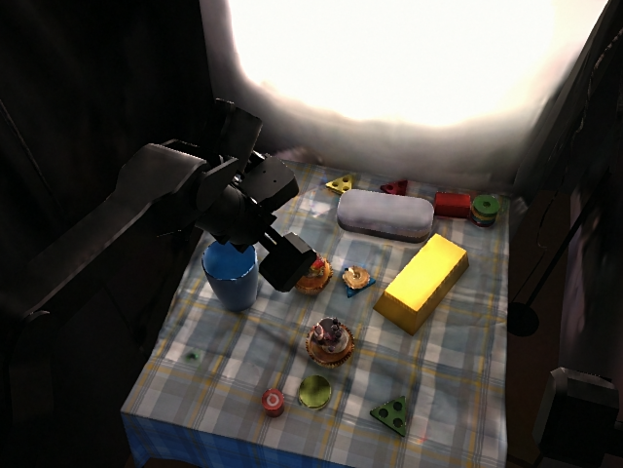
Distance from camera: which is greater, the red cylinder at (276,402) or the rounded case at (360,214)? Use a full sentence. Between the red cylinder at (276,402) and the rounded case at (360,214), the greater distance from the camera belongs to the rounded case.
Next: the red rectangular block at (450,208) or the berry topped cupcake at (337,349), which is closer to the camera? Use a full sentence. The nearer to the camera, of the red rectangular block at (450,208) and the berry topped cupcake at (337,349), is the berry topped cupcake.
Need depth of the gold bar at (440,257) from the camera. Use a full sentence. The range from the camera to the gold bar at (440,257) is 78.6 centimeters.
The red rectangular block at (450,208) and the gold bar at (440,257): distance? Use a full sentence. The vector from the red rectangular block at (450,208) to the gold bar at (440,257) has a length of 12.8 centimeters.
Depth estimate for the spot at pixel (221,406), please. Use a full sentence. The z-distance from the camera to the spot at pixel (221,406) is 69.4 centimeters.
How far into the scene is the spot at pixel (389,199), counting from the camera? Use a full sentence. Looking through the camera, the spot at pixel (389,199) is about 87.2 centimeters away.
